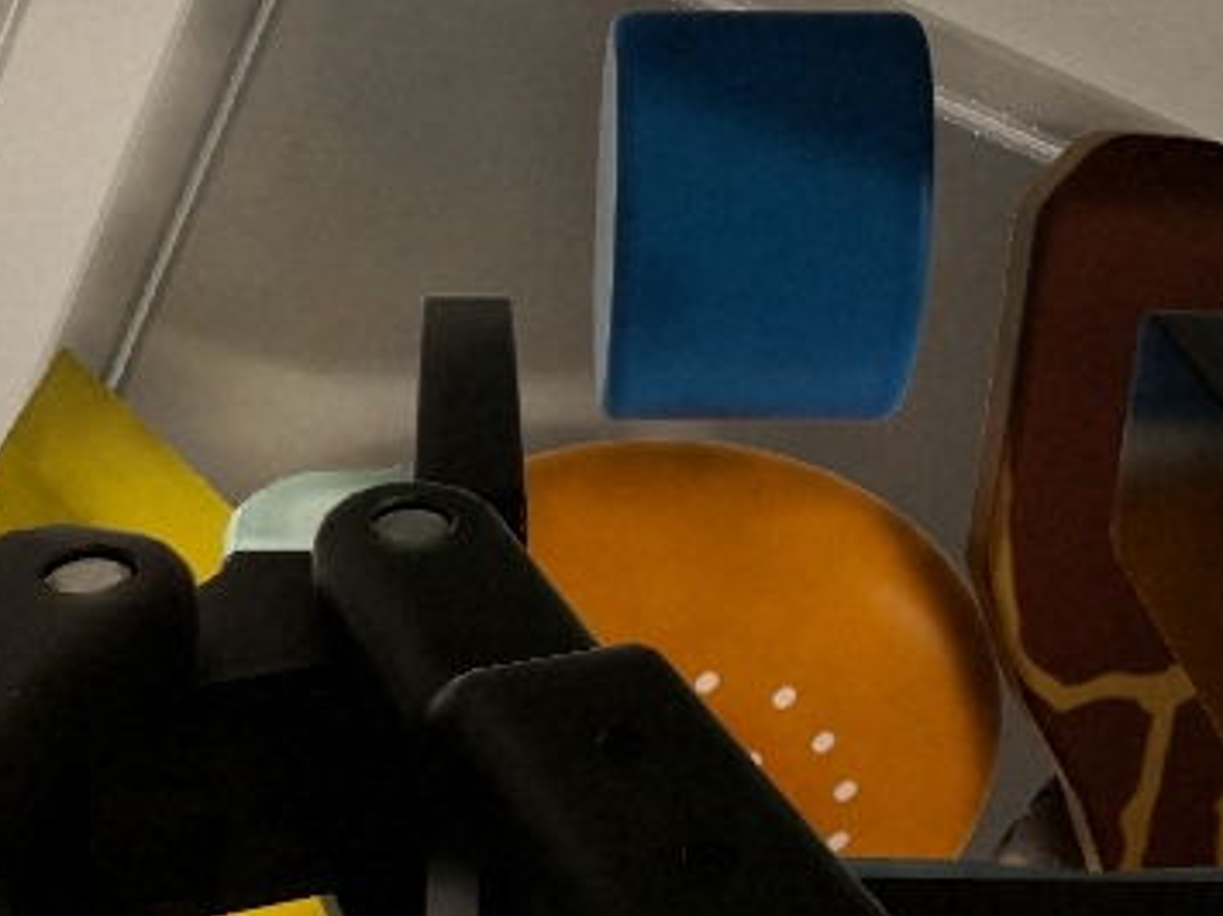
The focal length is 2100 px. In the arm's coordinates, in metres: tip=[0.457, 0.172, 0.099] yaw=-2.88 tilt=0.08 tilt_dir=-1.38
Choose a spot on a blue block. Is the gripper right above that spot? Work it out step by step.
Blue block: at (725, 253)
Where the gripper would land: (769, 327)
Gap right in the image ≈ -0.004 m
Gap up in the image ≈ 0.007 m
Image right, in the arm's axes = (cos(yaw), sin(yaw)) = (cos(-2.88), sin(-2.88)) = (-0.966, -0.259)
Image up, in the arm's axes = (-sin(yaw), cos(yaw)) = (0.259, -0.966)
Move = gap right × image right + gap up × image up = -0.004 × (-0.966, -0.259) + 0.007 × (0.259, -0.966) = (0.006, -0.006) m
New position = tip + move = (0.457, 0.172) + (0.006, -0.006) = (0.463, 0.166) m
Length of the move = √(0.006² + (-0.006)²) = 0.008 m
Lined up (within 0.02 m)? 0.008 < 0.02, so yes
